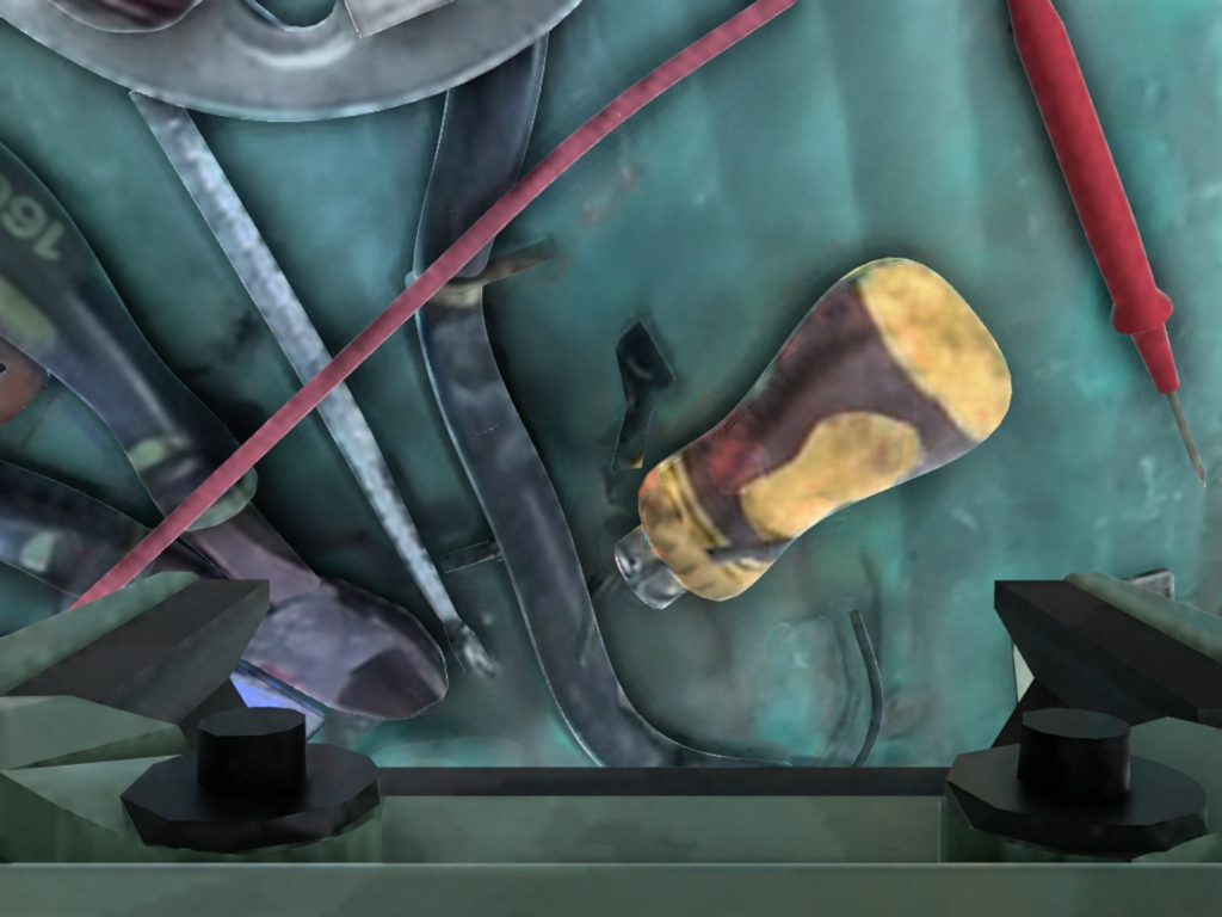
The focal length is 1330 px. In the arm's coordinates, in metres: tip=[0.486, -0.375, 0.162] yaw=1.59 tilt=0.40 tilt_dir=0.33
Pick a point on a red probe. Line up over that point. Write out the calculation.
Red probe: pixel (1092, 153)
Where the gripper would land: (562, 371)
Error right in the image ~ 0.086 m
Error up in the image ~ 0.037 m
Image right, in the arm's axes = (cos(yaw), sin(yaw)) = (cos(1.59), sin(1.59)) = (-0.019, 1.000)
Image up, in the arm's axes = (-sin(yaw), cos(yaw)) = (-1.000, -0.019)
Move = error right * image right + error up * image up = 0.086 * (-0.019, 1.000) + 0.037 * (-1.000, -0.019) = (-0.039, 0.085) m
New position = tip + move = (0.486, -0.375) + (-0.039, 0.085) = (0.447, -0.290) m
Length of the move = sqrt((-0.039)**2 + 0.085**2) = 0.094 m
Lined up to begin with (within 0.02 m)? 0.094 >= 0.02, so no
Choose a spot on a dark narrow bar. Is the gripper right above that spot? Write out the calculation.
Dark narrow bar: pixel (474, 555)
Where the gripper would land: (562, 371)
Error right in the image ~ -0.017 m
Error up in the image ~ -0.034 m
Image right, in the arm's axes = (cos(yaw), sin(yaw)) = (cos(1.59), sin(1.59)) = (-0.019, 1.000)
Image up, in the arm's axes = (-sin(yaw), cos(yaw)) = (-1.000, -0.019)
Move = error right * image right + error up * image up = -0.017 * (-0.019, 1.000) + (-0.034) * (-1.000, -0.019) = (0.034, -0.016) m
New position = tip + move = (0.486, -0.375) + (0.034, -0.016) = (0.520, -0.391) m
Length of the move = sqrt(0.034**2 + (-0.016)**2) = 0.038 m
Lined up (within 0.02 m)? 0.038 >= 0.02, so no
